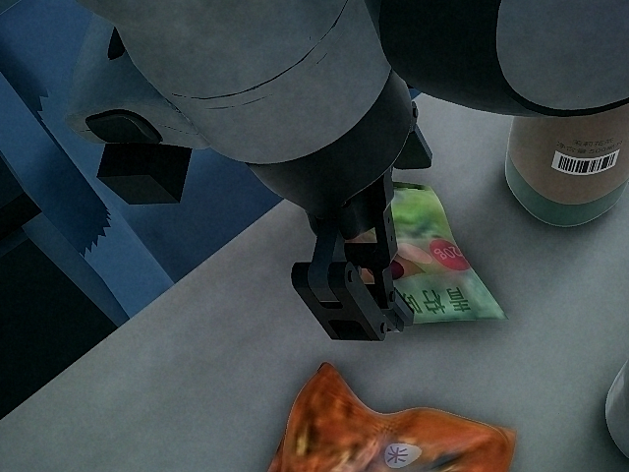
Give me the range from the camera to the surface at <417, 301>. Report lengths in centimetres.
48.3
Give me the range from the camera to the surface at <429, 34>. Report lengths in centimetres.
20.2
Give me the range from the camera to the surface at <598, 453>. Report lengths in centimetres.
46.1
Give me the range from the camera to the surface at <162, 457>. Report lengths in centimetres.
48.6
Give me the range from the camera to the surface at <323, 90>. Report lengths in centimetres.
31.6
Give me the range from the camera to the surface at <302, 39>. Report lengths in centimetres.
29.5
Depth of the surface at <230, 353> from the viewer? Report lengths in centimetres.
50.4
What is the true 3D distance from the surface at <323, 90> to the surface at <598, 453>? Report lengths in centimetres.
25.5
